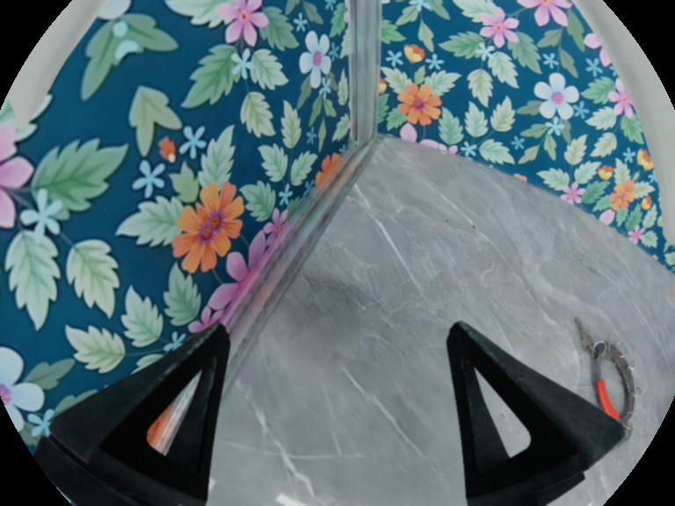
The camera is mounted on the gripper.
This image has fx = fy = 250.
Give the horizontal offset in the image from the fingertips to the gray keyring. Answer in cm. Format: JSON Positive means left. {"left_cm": -33.5}
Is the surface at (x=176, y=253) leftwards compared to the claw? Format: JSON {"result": true}
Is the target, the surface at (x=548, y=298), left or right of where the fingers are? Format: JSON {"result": "right"}
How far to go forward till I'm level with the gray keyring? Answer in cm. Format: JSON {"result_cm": 1.9}
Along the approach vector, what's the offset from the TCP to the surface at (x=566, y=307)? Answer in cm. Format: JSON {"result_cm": 10.2}
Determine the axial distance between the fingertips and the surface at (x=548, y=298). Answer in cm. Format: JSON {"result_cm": 11.9}
